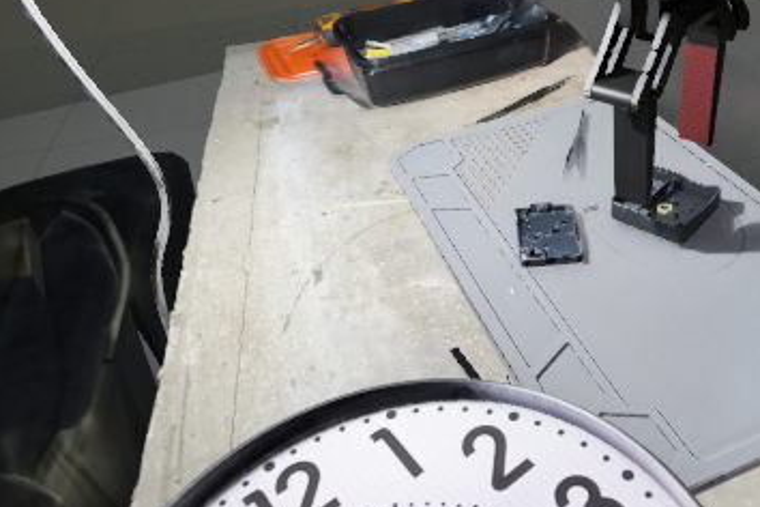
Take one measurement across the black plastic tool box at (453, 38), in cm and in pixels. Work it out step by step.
True span ≈ 19.6 cm
Edges: (350, 65), (553, 14)
Apparent span = √((553 − 350)² + (65 − 14)²) = 209 px
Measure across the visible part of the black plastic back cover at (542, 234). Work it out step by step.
True span ≈ 4.2 cm
Edges: (517, 238), (579, 230)
Apparent span = √((579 − 517)² + (238 − 230)²) = 63 px
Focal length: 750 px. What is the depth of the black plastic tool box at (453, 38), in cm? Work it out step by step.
Distance from the camera = focal length × true span ÷ apparent span = 750 × 19.6 ÷ 209 = 70.3 cm
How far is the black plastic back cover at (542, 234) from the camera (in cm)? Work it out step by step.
Distance from the camera = focal length × true span ÷ apparent span = 750 × 4.2 ÷ 63 = 50.0 cm
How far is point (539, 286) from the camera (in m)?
0.46
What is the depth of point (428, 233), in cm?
51.2
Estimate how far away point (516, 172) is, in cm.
56.7
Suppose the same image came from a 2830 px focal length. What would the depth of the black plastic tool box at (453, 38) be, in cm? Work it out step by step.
Distance from the camera = focal length × true span ÷ apparent span = 2830 × 19.6 ÷ 209 = 265.4 cm
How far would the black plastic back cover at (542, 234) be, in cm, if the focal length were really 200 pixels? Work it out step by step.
Distance from the camera = focal length × true span ÷ apparent span = 200 × 4.2 ÷ 63 = 13.3 cm
